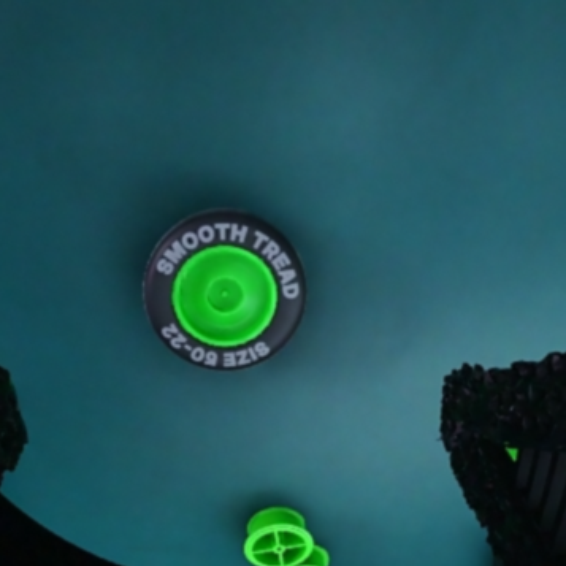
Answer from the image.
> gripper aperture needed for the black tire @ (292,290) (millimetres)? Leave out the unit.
49
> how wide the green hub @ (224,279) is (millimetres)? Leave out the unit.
31
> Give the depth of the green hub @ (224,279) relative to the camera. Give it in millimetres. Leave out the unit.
140
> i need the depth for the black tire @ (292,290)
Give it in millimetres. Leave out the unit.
135
